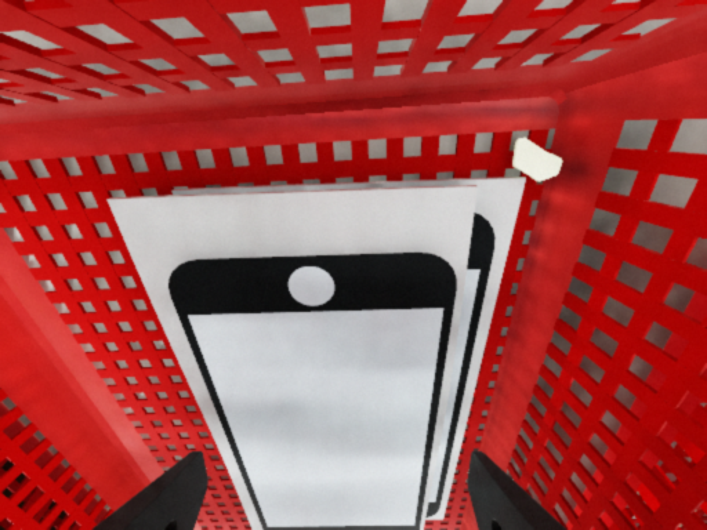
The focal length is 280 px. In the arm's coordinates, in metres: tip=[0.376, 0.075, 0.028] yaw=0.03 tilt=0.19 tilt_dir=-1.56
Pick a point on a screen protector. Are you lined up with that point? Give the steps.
Screen protector: pixel (345, 440)
Spot straight below the gripper: (339, 432)
Gap right in the image ≈ 0.002 m
Gap up in the image ≈ -0.005 m
Image right, in the arm's axes = (cos(yaw), sin(yaw)) = (cos(0.03), sin(0.03)) = (1.000, 0.030)
Image up, in the arm's axes = (-sin(yaw), cos(yaw)) = (-0.030, 1.000)
Move = gap right × image right + gap up × image up = 0.002 × (1.000, 0.030) + (-0.005) × (-0.030, 1.000) = (0.002, -0.005) m
Target = tip + move = (0.376, 0.075) + (0.002, -0.005) = (0.378, 0.070) m
Length of the move = √(0.002² + (-0.005)²) = 0.005 m
Lined up (within 0.02 m)? 0.005 < 0.02, so yes
